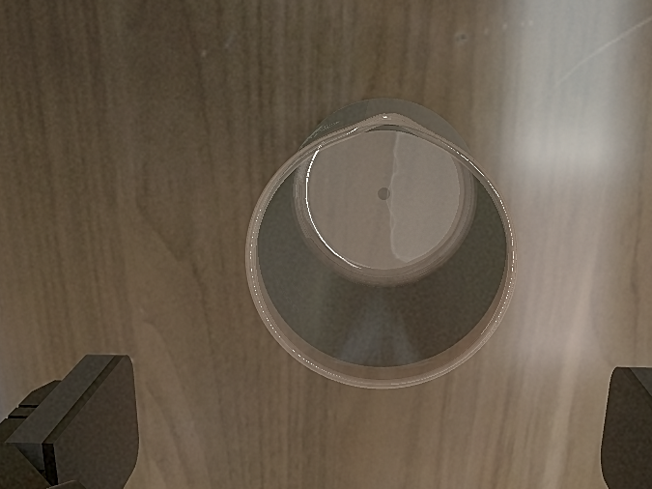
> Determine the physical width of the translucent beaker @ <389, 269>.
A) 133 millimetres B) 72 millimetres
B) 72 millimetres
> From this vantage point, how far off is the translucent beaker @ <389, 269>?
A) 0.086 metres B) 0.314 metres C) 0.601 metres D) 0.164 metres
B) 0.314 metres
